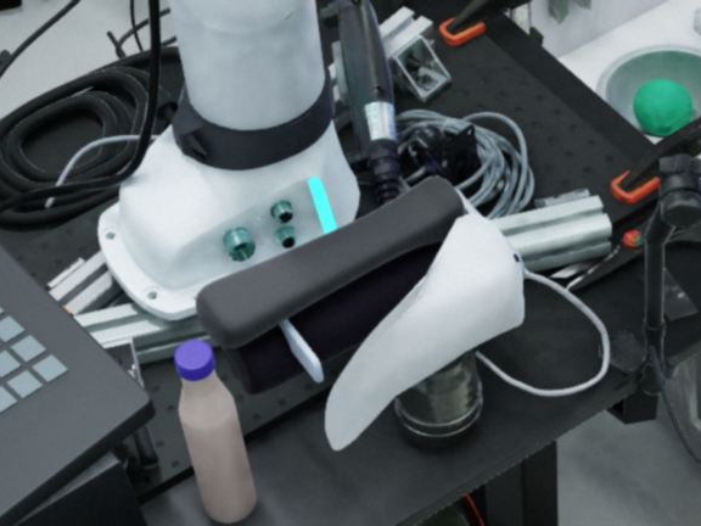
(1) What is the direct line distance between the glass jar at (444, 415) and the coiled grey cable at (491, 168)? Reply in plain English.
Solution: Straight line: 0.29 m.
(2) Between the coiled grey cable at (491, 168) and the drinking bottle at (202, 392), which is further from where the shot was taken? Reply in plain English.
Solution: That would be the coiled grey cable.
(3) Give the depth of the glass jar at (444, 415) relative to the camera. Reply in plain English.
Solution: Roughly 1.43 m.
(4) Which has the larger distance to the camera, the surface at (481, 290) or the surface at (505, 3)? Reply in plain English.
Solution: The surface at (505, 3) is more distant.
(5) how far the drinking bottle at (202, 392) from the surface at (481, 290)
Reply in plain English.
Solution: roughly 0.22 m
